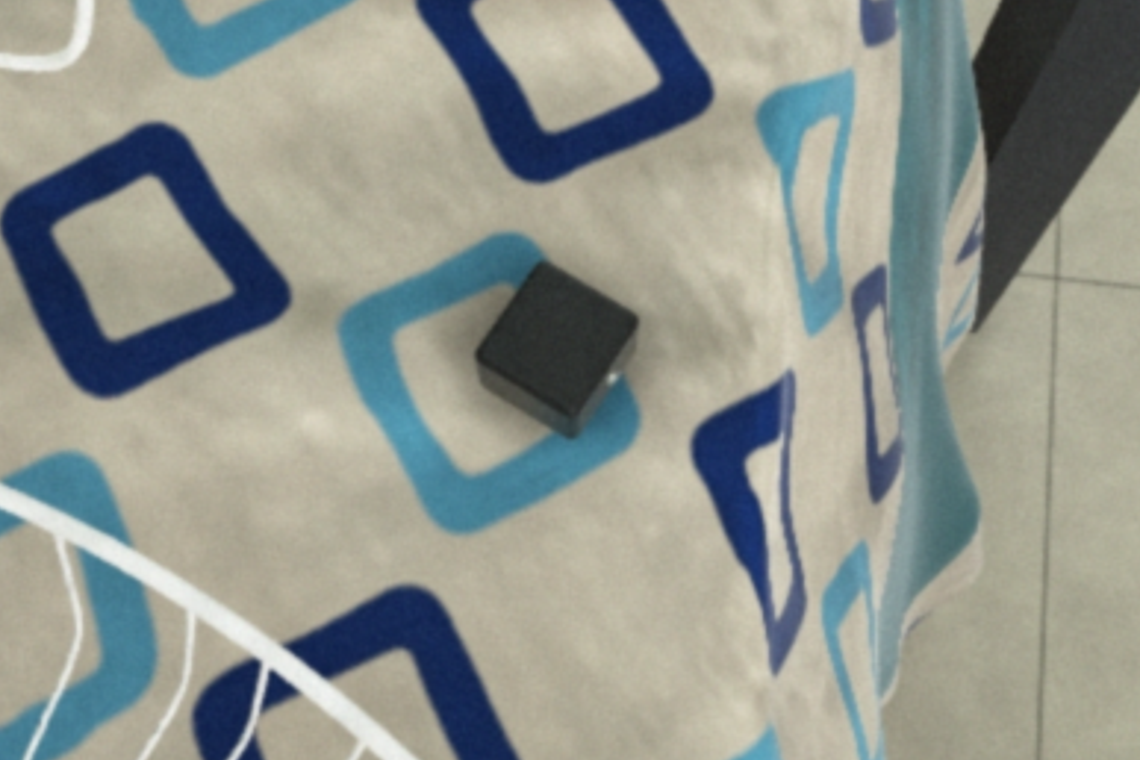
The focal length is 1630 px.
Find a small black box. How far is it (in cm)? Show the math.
Pixel: (552, 372)
Edge pixels: (516, 408), (596, 288)
Apparent span = √((596 − 516)² + (408 − 288)²) = 144 px
Real span ≈ 2.5 cm
Depth = focal length × real span / apparent span = 1630 × 2.5 / 144 = 28.3 cm
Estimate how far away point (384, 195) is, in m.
0.307
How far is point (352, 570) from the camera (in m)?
0.282
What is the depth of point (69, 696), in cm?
27.9
